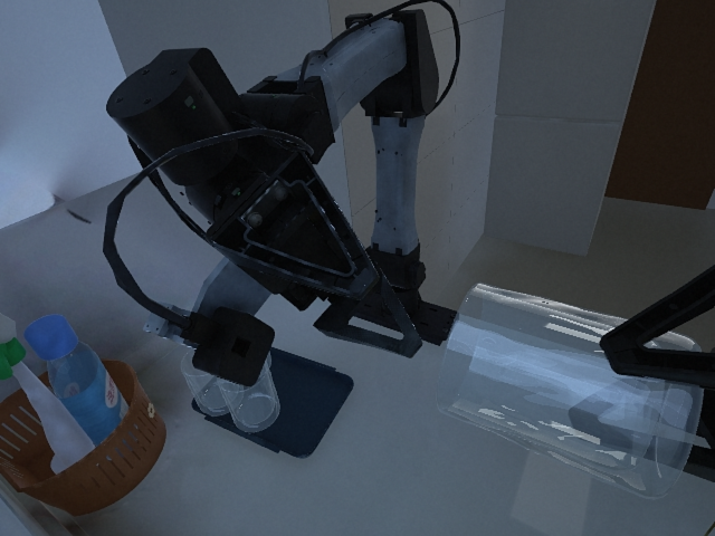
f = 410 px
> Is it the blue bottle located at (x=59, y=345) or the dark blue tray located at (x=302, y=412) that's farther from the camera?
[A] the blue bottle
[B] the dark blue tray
B
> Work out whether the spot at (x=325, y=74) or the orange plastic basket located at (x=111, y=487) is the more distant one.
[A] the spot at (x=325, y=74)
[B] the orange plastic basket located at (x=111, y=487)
B
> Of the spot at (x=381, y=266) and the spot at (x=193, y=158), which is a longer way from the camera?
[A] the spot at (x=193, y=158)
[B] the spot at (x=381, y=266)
B
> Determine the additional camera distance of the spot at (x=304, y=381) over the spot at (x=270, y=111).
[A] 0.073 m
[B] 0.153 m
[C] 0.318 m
C
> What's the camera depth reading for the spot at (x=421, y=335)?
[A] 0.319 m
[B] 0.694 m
B
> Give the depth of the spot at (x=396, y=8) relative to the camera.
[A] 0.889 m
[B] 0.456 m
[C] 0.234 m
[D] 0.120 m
B
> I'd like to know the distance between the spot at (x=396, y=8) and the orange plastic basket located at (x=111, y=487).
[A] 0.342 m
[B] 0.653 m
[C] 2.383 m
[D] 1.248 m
B
